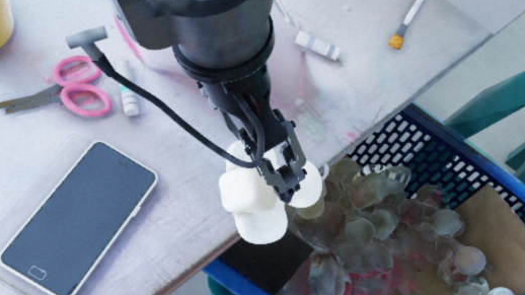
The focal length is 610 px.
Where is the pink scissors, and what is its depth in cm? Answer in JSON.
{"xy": [42, 99], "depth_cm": 66.4}
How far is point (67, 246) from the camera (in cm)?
59.9
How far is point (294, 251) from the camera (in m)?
0.948
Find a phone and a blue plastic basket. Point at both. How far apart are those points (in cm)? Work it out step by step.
Phone: pixel (108, 191), depth ≈ 63.4 cm
Blue plastic basket: pixel (505, 242), depth ≈ 99.8 cm
Gap in the image plane ≈ 53.6 cm
Depth gap = 99.8 - 63.4 = 36.4 cm
Total distance = sqrt(gap in the image plane^2 + depth gap^2) = sqrt(53.6^2 + 36.4^2) = 64.8 cm
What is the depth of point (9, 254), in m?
0.580
